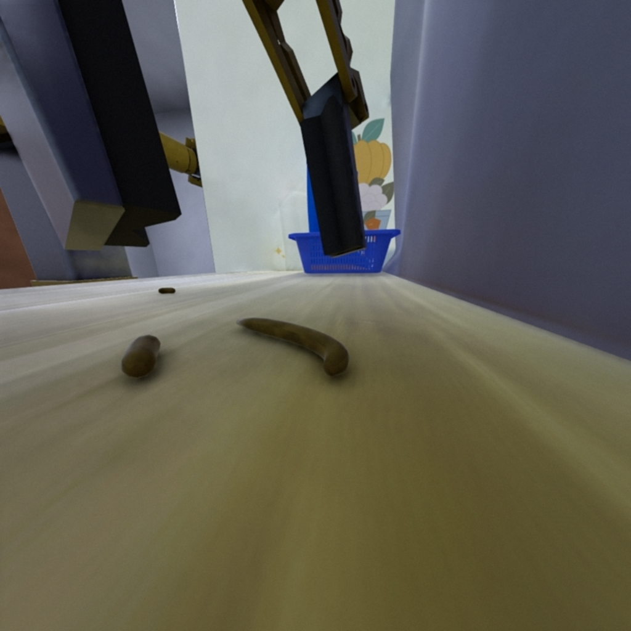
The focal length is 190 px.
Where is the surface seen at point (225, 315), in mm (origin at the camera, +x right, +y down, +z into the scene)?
(-60, 0, 128)

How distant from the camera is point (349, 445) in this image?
1.40 inches

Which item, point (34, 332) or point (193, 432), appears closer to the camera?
point (193, 432)

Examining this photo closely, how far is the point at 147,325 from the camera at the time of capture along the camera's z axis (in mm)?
110

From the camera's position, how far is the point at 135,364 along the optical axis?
0.05 m

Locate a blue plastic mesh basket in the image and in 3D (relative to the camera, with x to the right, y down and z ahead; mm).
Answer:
[384,239], at (159, -177, 446)

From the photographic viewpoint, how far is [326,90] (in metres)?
0.10

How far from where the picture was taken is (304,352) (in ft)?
0.24

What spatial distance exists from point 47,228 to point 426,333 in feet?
2.62

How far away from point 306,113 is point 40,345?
168mm

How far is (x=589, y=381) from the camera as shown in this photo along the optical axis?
0.05 metres

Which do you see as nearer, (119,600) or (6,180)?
(119,600)

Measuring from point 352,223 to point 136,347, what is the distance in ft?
0.33

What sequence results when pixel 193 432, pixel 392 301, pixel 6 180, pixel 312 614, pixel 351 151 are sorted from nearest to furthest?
pixel 312 614
pixel 193 432
pixel 351 151
pixel 392 301
pixel 6 180

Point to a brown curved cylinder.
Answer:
(337, 359)

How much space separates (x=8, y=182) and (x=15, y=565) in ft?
2.80

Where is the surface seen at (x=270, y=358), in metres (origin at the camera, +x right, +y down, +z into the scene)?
(-0.016, 0.015, 0.069)

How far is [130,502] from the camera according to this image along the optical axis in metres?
0.03

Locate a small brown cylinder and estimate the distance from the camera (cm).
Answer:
(136, 367), 5.4 cm

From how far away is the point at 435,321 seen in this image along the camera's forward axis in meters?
0.11
